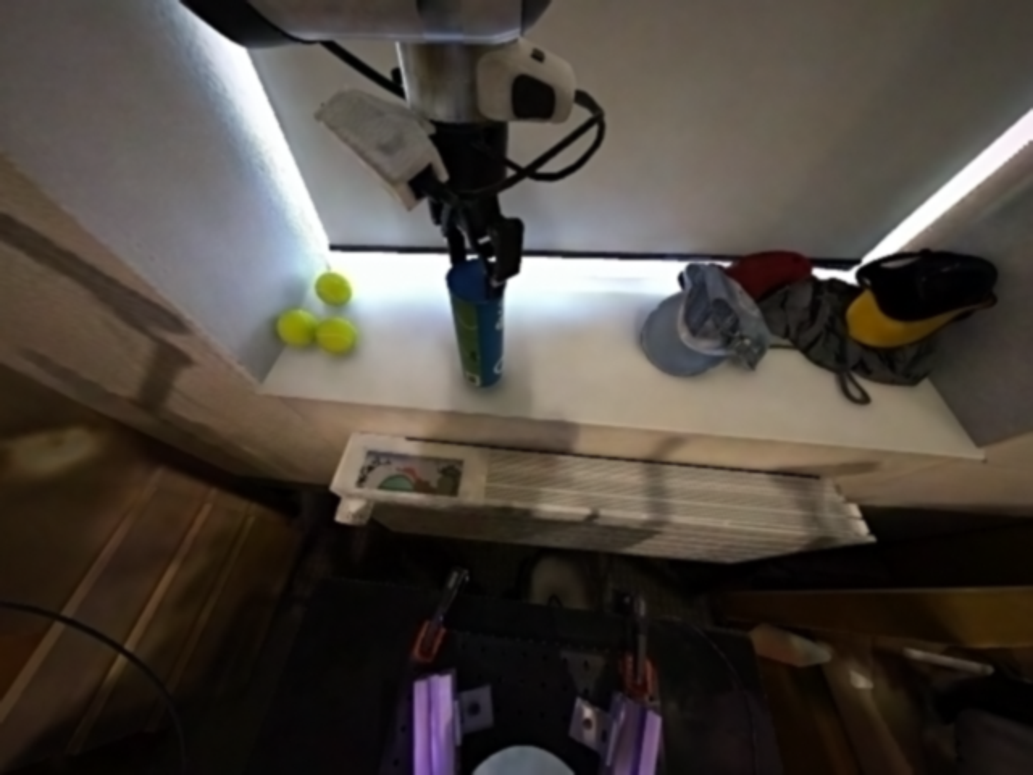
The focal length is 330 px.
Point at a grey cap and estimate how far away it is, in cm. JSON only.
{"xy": [691, 317], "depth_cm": 65.8}
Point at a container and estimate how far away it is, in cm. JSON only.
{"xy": [468, 323], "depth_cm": 43.0}
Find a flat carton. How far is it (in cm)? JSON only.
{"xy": [218, 630], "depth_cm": 81.7}
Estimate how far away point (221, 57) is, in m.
0.438
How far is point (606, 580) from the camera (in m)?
1.103
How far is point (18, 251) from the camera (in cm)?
35.4
